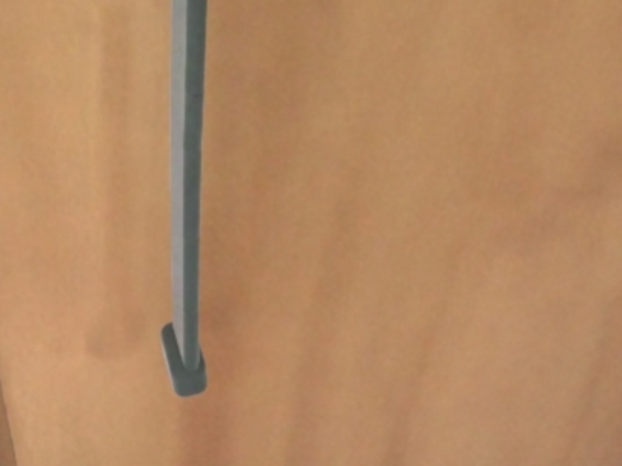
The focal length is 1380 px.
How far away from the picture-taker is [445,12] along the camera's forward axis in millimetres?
438

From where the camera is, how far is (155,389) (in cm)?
53.9

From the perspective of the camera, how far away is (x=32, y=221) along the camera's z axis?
445mm

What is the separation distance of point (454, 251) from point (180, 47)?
0.22m

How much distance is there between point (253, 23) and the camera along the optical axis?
16.28 inches

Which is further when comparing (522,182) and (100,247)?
(522,182)

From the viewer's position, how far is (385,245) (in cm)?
51.9

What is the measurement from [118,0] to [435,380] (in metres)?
0.27

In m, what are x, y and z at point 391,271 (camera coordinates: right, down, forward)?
(0.031, 0.015, 0.532)

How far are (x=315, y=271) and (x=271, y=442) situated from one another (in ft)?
0.37

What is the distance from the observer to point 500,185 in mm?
514

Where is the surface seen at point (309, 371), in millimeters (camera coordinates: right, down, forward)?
(-1, 56, 565)

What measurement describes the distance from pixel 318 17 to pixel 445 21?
0.149 ft

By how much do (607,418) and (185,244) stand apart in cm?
35.1

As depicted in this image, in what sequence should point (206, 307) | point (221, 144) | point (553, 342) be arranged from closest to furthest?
point (221, 144), point (206, 307), point (553, 342)

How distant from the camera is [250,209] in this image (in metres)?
0.48

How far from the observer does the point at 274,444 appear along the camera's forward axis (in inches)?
23.57

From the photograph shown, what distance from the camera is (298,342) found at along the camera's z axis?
0.55 meters

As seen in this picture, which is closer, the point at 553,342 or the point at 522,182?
the point at 522,182

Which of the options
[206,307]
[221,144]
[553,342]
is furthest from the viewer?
[553,342]

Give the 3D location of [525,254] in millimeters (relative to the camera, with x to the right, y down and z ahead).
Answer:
(86, 9, 554)

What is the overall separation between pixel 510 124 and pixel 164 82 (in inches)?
5.34

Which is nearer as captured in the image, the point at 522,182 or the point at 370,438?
the point at 522,182
